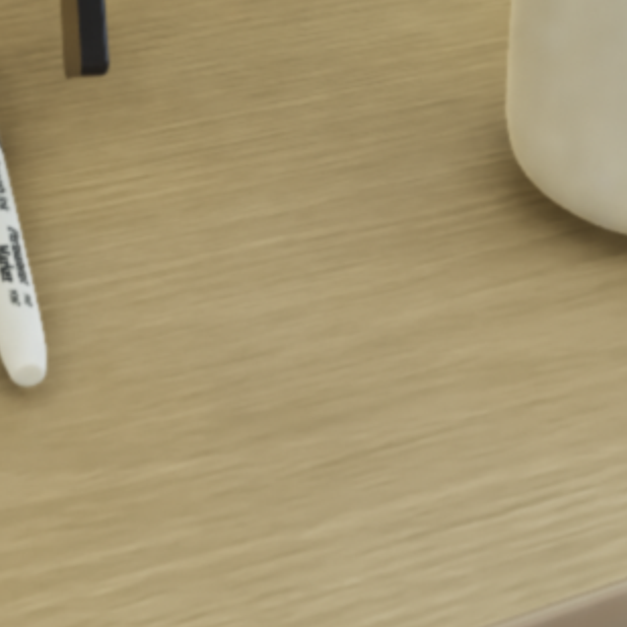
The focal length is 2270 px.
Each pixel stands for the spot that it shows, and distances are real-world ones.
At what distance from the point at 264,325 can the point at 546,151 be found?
3.81 inches

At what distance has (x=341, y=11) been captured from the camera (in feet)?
2.22

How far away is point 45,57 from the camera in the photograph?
24.68 inches

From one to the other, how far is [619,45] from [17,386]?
169mm

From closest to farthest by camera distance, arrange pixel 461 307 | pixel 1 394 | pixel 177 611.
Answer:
pixel 177 611
pixel 1 394
pixel 461 307

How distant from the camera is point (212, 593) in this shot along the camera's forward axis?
469 millimetres

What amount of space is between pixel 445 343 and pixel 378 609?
9.8cm

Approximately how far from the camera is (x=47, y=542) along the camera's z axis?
1.551 ft

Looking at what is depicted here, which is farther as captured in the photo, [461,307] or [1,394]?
[461,307]

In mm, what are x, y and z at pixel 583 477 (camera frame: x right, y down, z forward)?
(62, 38, 522)

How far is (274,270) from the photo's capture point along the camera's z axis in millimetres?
566

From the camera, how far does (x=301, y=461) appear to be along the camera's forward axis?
508 mm

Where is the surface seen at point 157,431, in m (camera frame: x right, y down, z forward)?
(-0.035, 0.026, 0.508)

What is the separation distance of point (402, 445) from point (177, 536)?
6.5 cm

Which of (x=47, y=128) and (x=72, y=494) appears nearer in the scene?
(x=72, y=494)

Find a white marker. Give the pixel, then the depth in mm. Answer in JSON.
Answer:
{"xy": [5, 297], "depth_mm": 519}

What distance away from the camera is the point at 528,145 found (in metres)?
0.60

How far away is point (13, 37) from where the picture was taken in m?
0.63
